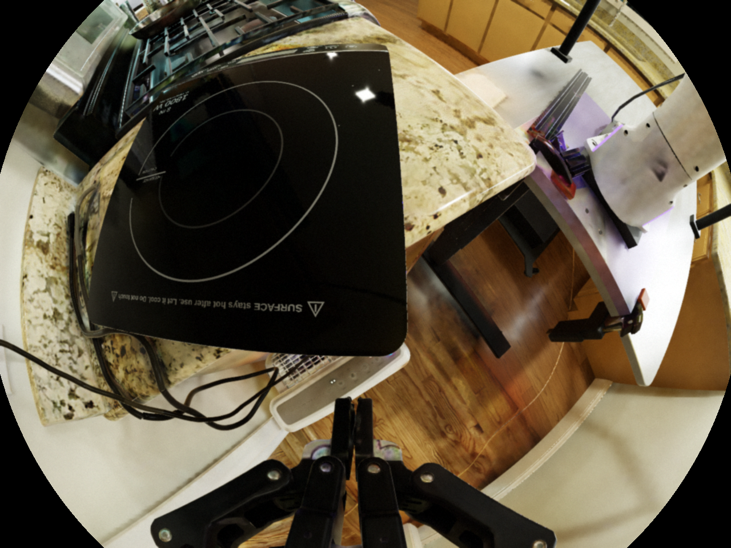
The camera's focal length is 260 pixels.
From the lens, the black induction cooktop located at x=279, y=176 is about 16.8 cm away.
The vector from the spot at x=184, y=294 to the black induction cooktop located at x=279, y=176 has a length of 10.6 cm.
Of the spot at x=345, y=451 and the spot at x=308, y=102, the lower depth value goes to the spot at x=345, y=451.
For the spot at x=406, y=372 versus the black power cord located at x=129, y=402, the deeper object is the spot at x=406, y=372.
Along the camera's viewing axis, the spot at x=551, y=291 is 113.3 cm out.
